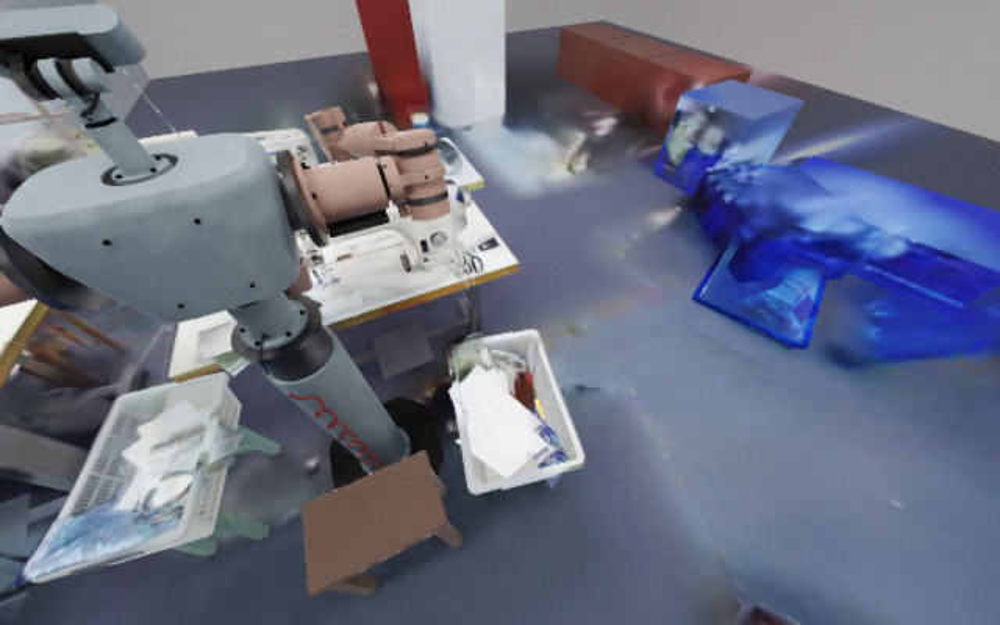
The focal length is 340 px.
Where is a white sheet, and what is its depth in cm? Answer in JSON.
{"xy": [489, 433], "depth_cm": 105.8}
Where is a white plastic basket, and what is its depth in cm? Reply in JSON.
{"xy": [99, 486], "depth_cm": 98.1}
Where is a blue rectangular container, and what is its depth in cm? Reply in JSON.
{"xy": [766, 335], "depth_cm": 160.1}
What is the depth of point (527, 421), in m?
1.106
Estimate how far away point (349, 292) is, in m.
1.100
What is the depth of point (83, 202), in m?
0.423
